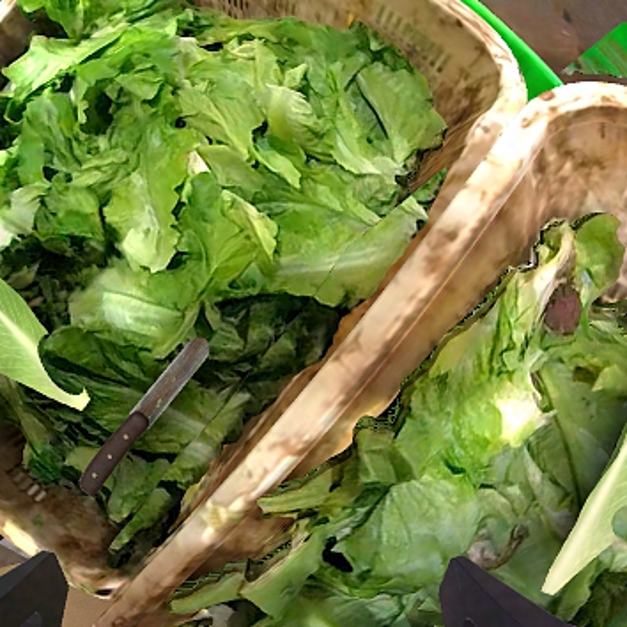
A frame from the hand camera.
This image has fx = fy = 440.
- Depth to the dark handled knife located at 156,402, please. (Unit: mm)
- Relative to the camera, the dark handled knife located at 156,402 sits at a depth of 352mm.
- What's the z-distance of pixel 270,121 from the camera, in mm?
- Pixel 270,121 has a depth from the camera of 347mm.
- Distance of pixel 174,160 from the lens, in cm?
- Pixel 174,160 is at a depth of 34.6cm.
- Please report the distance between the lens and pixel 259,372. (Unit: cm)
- The camera sees pixel 259,372 at a depth of 22.2cm.
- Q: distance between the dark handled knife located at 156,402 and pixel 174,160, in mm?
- The real-world distance between the dark handled knife located at 156,402 and pixel 174,160 is approximately 211mm.
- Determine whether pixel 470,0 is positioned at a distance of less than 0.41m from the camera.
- No.
